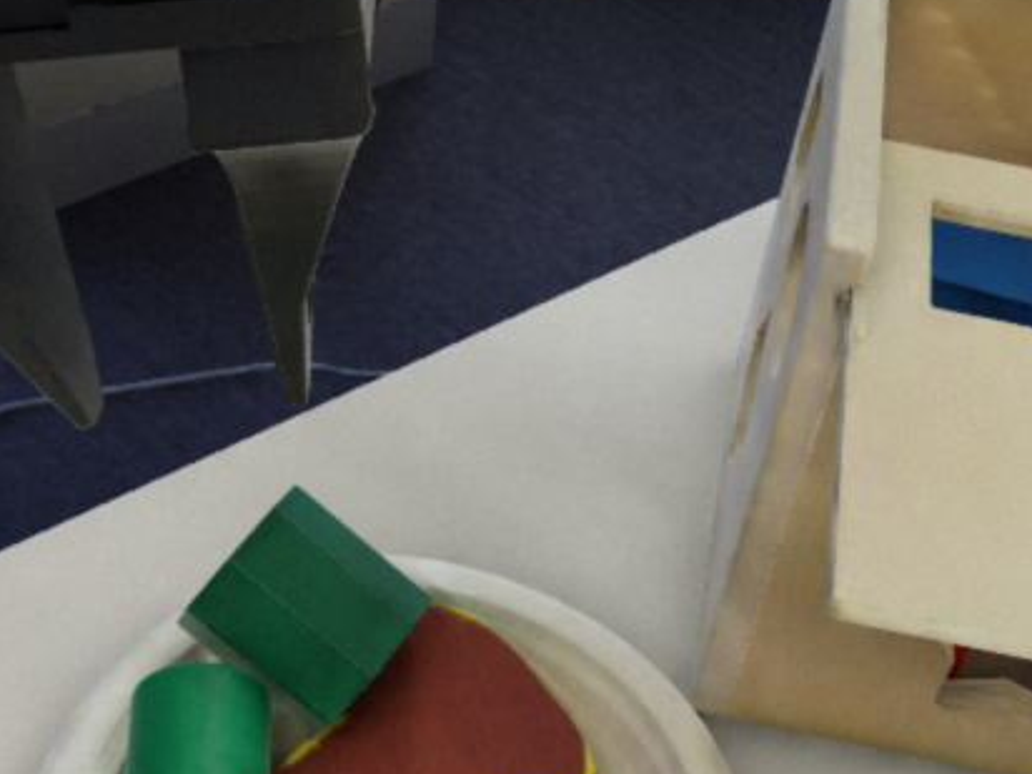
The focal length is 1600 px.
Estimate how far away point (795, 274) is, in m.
0.36
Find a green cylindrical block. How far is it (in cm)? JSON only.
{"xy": [216, 722], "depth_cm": 32.8}
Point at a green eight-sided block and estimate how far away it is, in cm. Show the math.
Pixel: (334, 602)
Edges: (233, 551), (377, 671)
Apparent span = √((377 - 233)² + (671 - 551)²) = 187 px
Real span ≈ 4.0 cm
Distance from the camera = focal length × real span / apparent span = 1600 × 4.0 / 187 = 34.2 cm
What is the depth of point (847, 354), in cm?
28.0
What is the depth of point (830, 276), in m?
0.29
